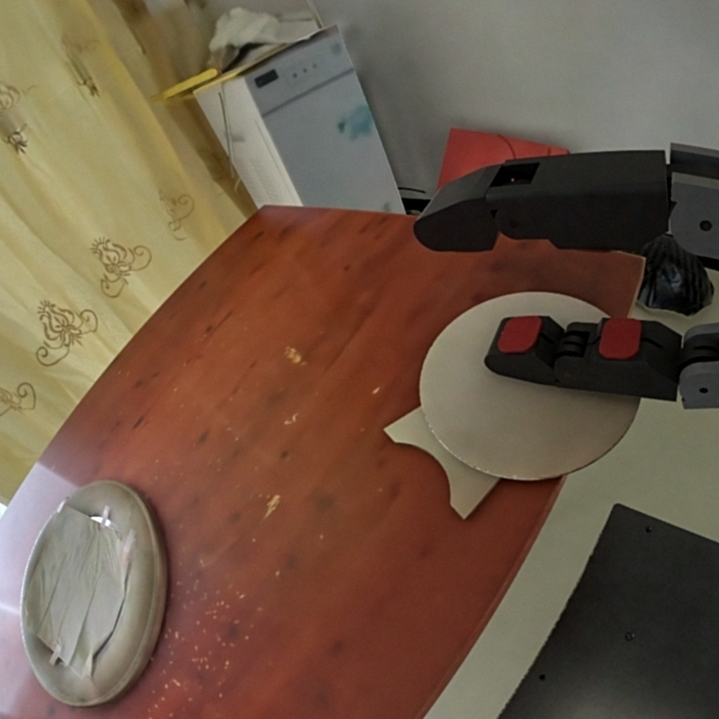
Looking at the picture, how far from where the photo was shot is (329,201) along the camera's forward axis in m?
1.027

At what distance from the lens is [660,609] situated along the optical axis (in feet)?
1.289

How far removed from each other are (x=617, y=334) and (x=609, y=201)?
0.116 m

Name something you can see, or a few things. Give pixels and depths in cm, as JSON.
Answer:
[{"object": "white cabinet", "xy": [274, 71], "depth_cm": 78.4}]

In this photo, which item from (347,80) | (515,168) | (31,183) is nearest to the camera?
(515,168)

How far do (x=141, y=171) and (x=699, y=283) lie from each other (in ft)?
4.981

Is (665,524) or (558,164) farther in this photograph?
(665,524)

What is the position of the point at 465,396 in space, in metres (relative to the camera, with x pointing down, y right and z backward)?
(0.027, 0.079, -0.321)

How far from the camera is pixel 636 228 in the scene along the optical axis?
0.165 metres

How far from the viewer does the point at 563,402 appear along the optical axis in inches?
11.29

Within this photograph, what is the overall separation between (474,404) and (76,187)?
0.983 m

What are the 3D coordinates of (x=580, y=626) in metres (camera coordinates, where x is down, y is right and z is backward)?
(0.333, 0.272, -0.426)

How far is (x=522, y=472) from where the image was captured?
26.8cm

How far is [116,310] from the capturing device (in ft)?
3.013

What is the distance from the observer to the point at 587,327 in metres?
0.278

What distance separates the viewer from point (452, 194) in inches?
9.02

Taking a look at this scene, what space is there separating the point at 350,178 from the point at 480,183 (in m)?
0.919

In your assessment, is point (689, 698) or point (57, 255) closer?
point (689, 698)
